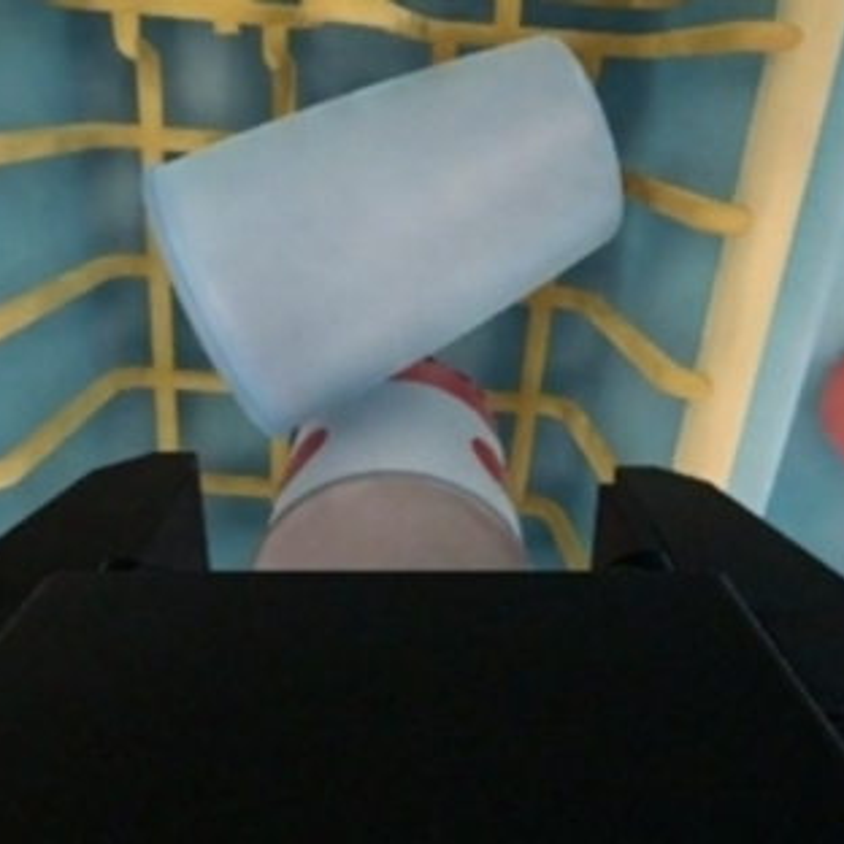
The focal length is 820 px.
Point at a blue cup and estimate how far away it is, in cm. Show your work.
Location: (315, 298)
Endpoints: (184, 313), (616, 159)
Apparent span = √((616 - 184)² + (313 - 159)²) = 459 px
True span ≈ 6.9 cm
Distance = focal length × true span / apparent span = 820 × 6.9 / 459 = 12.3 cm
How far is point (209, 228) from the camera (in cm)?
12.0
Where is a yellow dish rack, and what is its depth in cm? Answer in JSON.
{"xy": [761, 236], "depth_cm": 11.3}
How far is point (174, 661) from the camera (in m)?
0.03
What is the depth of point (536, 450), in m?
0.19
